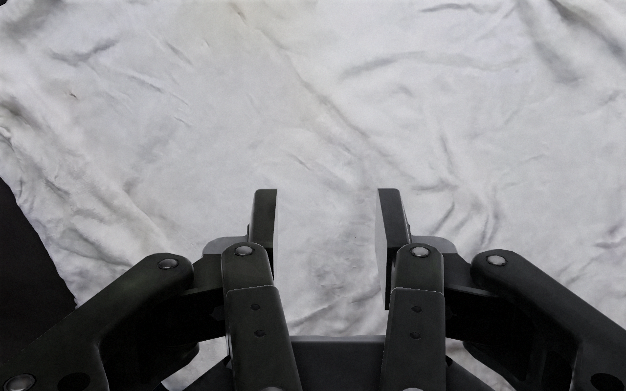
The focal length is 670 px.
**Is the point at x=149, y=22 located on the left relative to the gripper in this image? Return JSON.**
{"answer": true}

**If the hand keeps moving straight where it points, how far until the fingertips are level with the point at x=149, y=22? [m] No need to be exact. Return JSON.**
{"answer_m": 0.16}

**Where do I need to move, side to side and up and down, to be pointing at the point at x=262, y=20? [m] No need to be exact. Return JSON. Positive means right and up.**
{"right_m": -0.03, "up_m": 0.03}

**How far is the point at x=262, y=20 in front of your fingers, counting only the direction they point? [m] No need to be exact. Return JSON.**
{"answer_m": 0.15}

**How far must you still advance to be level with the point at x=430, y=126? [m] No need to be exact. Return JSON.**
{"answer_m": 0.13}

